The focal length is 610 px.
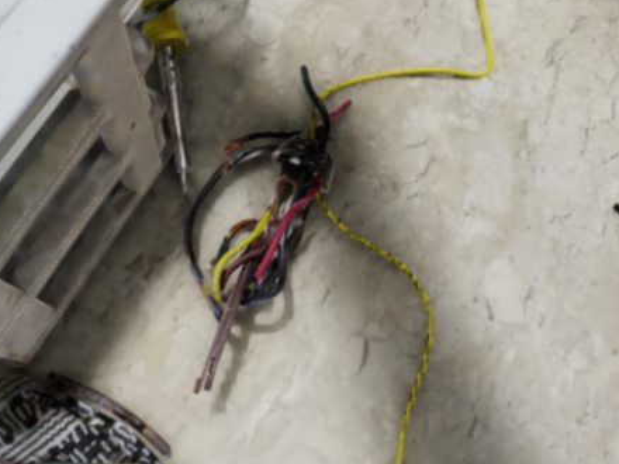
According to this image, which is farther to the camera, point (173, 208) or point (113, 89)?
point (173, 208)

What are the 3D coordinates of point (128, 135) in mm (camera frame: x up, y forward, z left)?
(41, 261, 77)

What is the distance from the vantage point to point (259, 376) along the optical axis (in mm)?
314

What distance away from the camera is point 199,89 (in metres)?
0.350

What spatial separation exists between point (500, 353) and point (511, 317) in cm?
2.1

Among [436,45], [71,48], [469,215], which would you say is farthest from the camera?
[436,45]

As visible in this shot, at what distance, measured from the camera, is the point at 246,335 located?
31.8cm

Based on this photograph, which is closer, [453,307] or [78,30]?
[78,30]

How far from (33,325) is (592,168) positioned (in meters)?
0.319

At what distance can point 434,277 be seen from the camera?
33.9 cm

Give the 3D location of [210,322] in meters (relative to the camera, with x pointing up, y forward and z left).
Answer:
(-0.047, 0.318, 0.052)

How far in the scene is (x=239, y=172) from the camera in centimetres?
34.1

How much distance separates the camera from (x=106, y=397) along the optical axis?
0.976ft

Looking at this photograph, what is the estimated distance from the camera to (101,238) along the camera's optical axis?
1.011ft

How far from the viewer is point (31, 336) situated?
0.284 m

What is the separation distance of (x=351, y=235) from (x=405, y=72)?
0.107 metres

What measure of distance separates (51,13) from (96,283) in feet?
0.538
